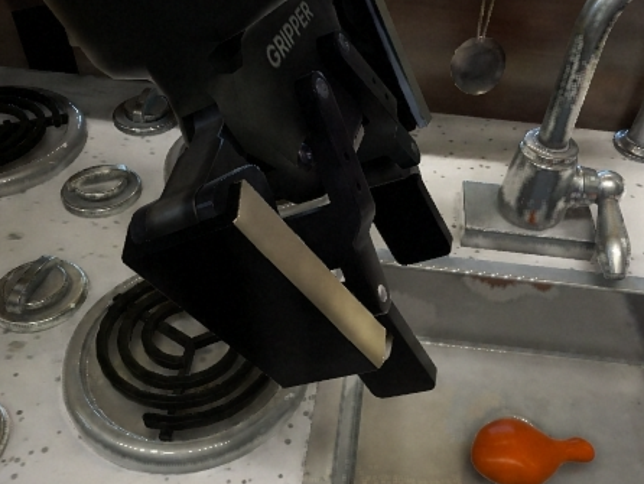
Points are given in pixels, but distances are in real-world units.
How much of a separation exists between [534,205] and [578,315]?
85 millimetres

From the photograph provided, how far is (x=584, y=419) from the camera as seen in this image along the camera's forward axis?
0.401 m

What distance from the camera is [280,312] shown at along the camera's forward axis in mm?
134

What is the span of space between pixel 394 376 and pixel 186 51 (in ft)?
0.370

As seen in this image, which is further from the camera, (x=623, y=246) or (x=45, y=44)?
(x=45, y=44)

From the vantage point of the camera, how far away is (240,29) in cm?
13.3

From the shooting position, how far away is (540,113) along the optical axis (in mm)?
516

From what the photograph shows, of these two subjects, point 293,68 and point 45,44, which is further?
point 45,44

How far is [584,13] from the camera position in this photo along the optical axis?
1.035ft

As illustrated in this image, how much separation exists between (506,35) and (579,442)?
30.4 centimetres

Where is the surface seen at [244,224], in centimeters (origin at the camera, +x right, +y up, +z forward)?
(-1.4, 0.3, 11.5)

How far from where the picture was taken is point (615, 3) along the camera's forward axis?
30.6cm

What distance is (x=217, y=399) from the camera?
0.319 meters

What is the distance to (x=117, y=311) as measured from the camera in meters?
0.353

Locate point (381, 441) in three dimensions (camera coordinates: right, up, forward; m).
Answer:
(0.038, -0.126, 0.390)

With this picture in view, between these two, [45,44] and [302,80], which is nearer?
[302,80]

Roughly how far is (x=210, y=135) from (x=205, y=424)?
20.8 centimetres
